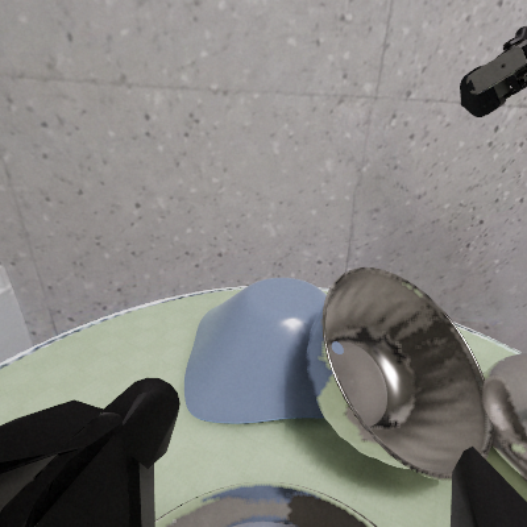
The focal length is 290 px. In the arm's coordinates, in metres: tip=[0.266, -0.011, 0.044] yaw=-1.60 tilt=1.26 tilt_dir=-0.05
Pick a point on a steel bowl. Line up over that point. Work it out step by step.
Steel bowl: at (399, 344)
Going straight down, the gripper lands: below the image
Error right in the image: about 0.104 m
Error up in the image: about 0.177 m
Image right, in the arm's axes = (cos(yaw), sin(yaw)) = (cos(-1.60), sin(-1.60)) = (-0.029, -1.000)
Image up, in the arm's axes = (-sin(yaw), cos(yaw)) = (1.000, -0.029)
Move = error right * image right + error up * image up = 0.104 * (-0.029, -1.000) + 0.177 * (1.000, -0.029) = (0.174, -0.109) m
Goal = tip + move = (0.266, -0.011) + (0.174, -0.109) = (0.440, -0.120) m
Length of the move = sqrt(0.174^2 + (-0.109)^2) = 0.205 m
Lined up already (within 0.02 m)? 0.205 >= 0.02, so no
